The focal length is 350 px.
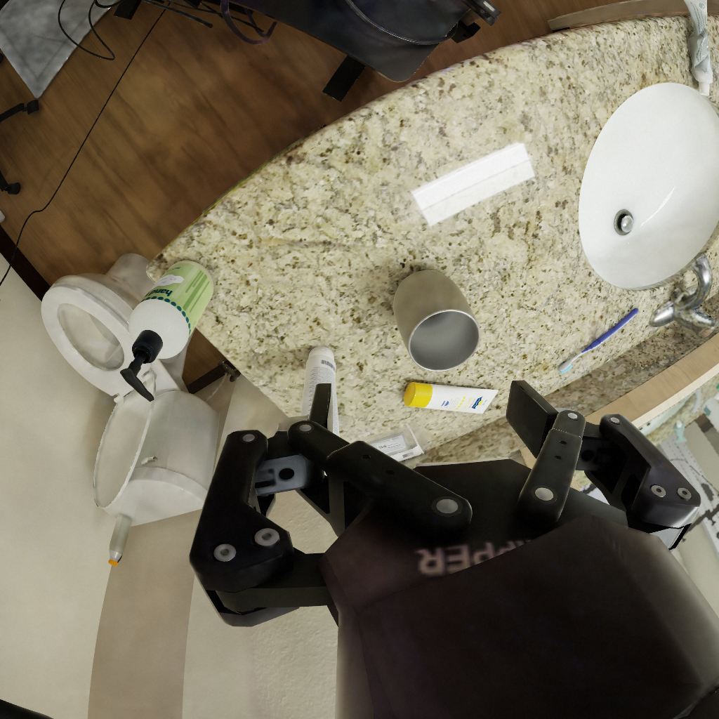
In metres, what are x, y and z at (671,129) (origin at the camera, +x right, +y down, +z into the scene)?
(0.573, -0.422, 0.359)

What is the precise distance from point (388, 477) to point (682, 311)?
684 millimetres

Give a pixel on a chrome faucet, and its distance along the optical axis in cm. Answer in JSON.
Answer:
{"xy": [682, 307], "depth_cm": 43.6}

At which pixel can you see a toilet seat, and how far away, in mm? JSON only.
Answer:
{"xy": [55, 328], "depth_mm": 855}

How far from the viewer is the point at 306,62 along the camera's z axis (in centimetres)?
81.1

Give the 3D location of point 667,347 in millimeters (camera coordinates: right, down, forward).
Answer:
(580, -23, 483)

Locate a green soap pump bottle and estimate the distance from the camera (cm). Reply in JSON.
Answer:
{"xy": [173, 295], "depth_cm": 31.7}

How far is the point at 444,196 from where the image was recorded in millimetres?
361

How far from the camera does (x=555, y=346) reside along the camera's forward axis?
0.514m

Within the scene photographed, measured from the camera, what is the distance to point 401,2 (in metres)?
0.283

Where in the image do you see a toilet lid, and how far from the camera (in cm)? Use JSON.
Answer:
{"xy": [111, 456], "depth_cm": 87.9}

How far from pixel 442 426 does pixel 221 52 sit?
4.086 ft

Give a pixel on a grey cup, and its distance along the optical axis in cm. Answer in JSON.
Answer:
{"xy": [441, 316], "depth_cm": 44.2}

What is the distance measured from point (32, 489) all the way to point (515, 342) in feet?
4.952

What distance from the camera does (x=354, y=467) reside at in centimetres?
8.7

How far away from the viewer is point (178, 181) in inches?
39.74

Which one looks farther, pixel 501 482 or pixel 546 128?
pixel 546 128

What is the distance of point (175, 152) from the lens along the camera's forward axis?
941 mm

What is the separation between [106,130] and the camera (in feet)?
2.728

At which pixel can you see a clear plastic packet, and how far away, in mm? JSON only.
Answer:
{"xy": [406, 436], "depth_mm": 618}

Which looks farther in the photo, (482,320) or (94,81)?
(94,81)

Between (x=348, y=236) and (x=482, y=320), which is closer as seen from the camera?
(x=348, y=236)

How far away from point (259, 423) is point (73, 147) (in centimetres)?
127.0
